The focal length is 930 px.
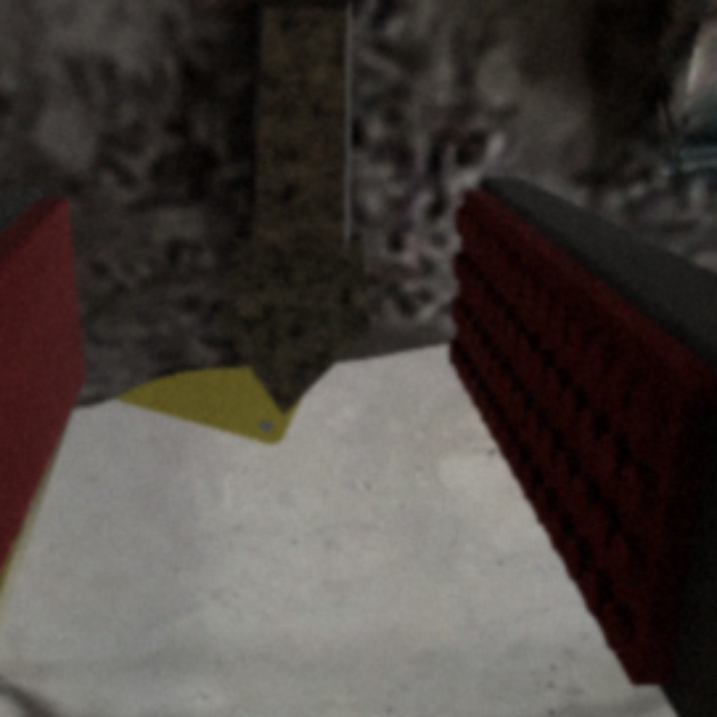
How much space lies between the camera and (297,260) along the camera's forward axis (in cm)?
16.5

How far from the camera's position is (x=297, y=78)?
0.465 ft

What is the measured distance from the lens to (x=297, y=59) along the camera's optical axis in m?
0.140

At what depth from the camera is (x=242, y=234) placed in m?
0.162

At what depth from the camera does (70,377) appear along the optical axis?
3.82 inches

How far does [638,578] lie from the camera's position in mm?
58

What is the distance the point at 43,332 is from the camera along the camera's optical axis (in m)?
0.085

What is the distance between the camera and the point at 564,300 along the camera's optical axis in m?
0.071

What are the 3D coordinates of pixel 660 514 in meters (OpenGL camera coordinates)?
(0.017, -0.009, -0.055)
